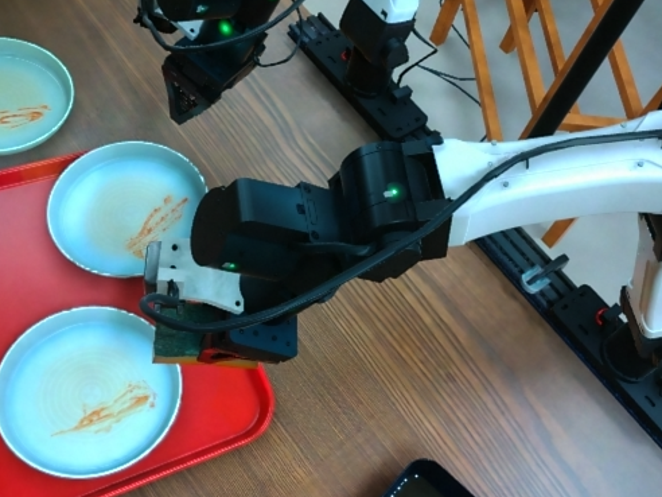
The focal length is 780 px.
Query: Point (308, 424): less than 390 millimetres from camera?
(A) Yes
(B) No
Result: (B) No
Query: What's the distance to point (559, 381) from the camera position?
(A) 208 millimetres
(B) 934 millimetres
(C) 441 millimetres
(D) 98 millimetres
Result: (B) 934 millimetres
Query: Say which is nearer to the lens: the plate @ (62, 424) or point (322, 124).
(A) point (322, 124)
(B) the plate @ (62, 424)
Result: (B) the plate @ (62, 424)
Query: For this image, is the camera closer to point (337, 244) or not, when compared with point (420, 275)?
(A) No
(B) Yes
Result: (B) Yes
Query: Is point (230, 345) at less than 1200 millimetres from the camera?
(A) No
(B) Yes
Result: (B) Yes
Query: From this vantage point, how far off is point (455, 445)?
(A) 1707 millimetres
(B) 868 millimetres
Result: (B) 868 millimetres
